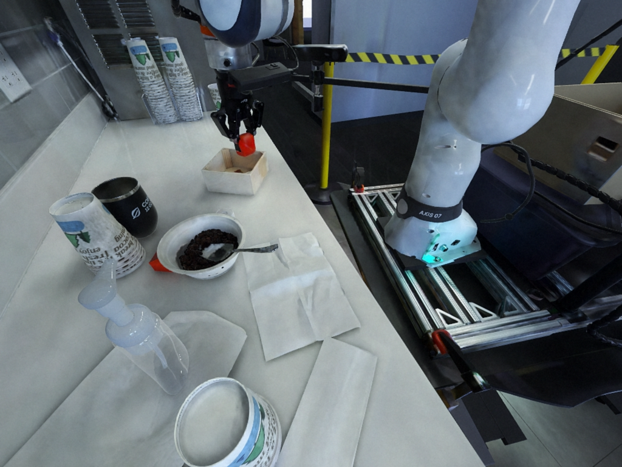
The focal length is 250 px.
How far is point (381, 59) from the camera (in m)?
1.534
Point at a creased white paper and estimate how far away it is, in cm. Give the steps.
Pixel: (282, 283)
Endpoints: (252, 305), (336, 275)
Apparent size = sqrt((336 - 252)**2 + (305 - 275)**2) = 89 px
True size ~ 16.0 cm
Distance from the camera = focal length * true size / apparent size = 250 * 16.0 / 89 = 44.9 cm
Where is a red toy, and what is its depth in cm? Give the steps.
Pixel: (246, 150)
Endpoints: (245, 132), (245, 156)
Apparent size = 156 - 132 = 24 px
True size ~ 5.8 cm
Distance from the camera = focal length * true size / apparent size = 250 * 5.8 / 24 = 60.4 cm
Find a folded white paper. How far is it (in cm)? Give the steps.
Pixel: (334, 405)
Endpoints: (300, 401), (361, 424)
Apparent size = sqrt((361 - 300)**2 + (424 - 401)**2) = 65 px
True size ~ 7.9 cm
Distance from the camera = focal length * true size / apparent size = 250 * 7.9 / 65 = 30.4 cm
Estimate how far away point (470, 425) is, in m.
0.897
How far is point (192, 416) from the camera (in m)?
0.206
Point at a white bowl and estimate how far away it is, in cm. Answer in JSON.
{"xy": [170, 244], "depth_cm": 46.3}
